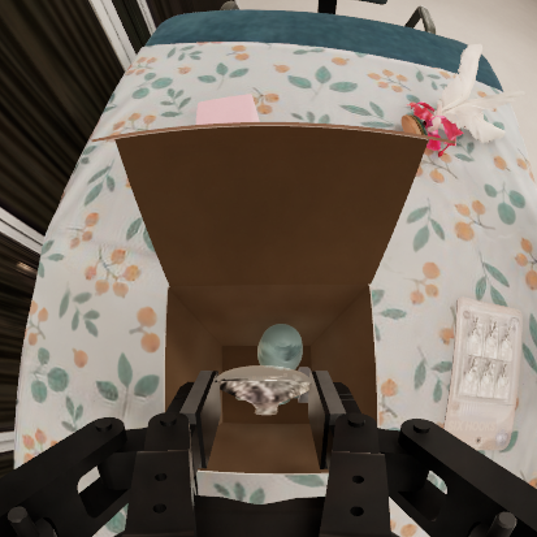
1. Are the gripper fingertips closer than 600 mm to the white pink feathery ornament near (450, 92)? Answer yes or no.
yes
